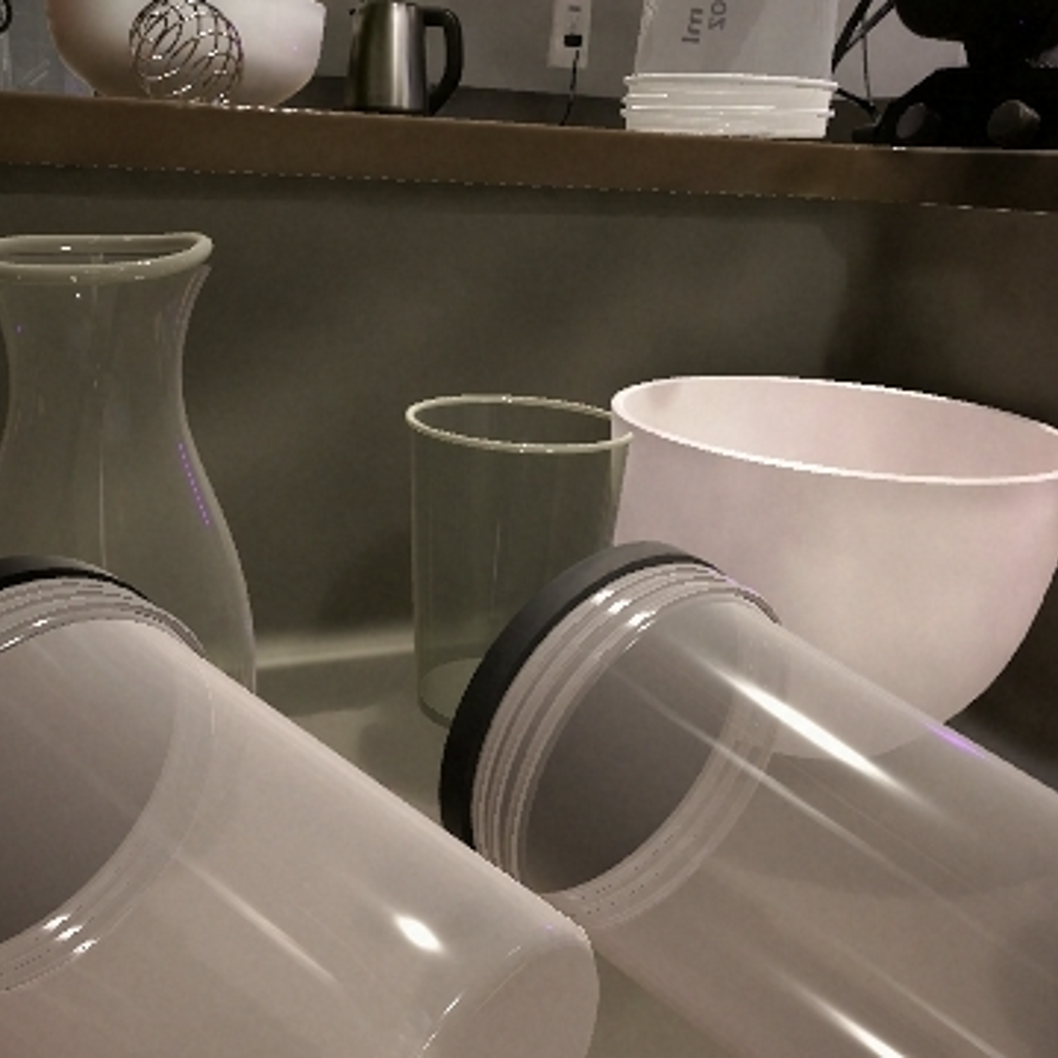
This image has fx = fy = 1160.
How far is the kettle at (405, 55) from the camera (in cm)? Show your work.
Real size ≈ 16.9 cm
Opposite edges: (350, 52), (463, 60)
Size in pixels = √((463 - 350)² + (60 - 52)²) = 113 px
Depth = focal length × real size / size in pixels = 1160 × 16.9 / 113 = 173.5 cm
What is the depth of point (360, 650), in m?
0.431
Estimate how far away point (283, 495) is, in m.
0.408
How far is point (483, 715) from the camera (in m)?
0.246
